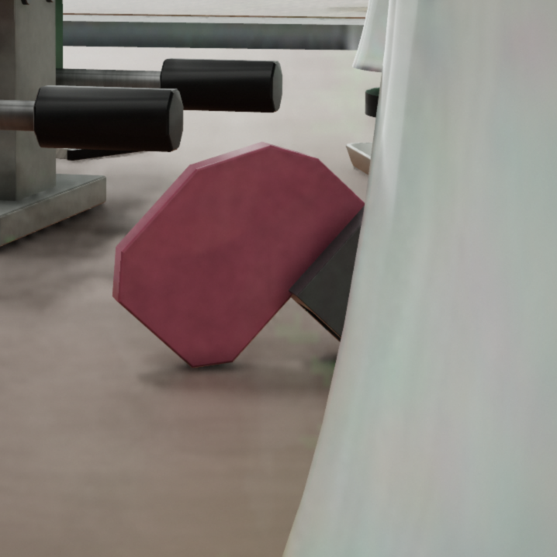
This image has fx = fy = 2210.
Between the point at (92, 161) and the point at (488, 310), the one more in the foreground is the point at (488, 310).
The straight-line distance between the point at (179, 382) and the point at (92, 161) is 511mm.
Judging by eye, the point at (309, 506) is 275mm from the camera.
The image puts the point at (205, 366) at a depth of 566mm.
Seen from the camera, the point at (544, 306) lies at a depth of 233mm.
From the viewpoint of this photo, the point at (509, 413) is 236mm away.
